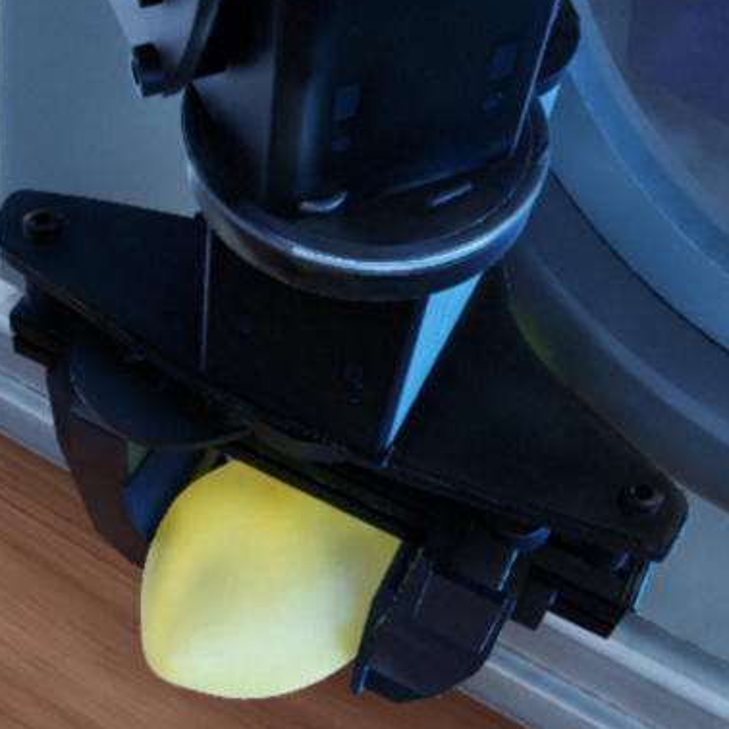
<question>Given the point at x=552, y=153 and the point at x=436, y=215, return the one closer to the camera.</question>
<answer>the point at x=436, y=215</answer>
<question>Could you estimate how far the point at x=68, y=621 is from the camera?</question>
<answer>0.295 m</answer>
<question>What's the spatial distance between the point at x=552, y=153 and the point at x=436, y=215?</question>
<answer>0.084 m</answer>
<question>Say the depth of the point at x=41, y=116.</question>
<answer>0.274 m</answer>
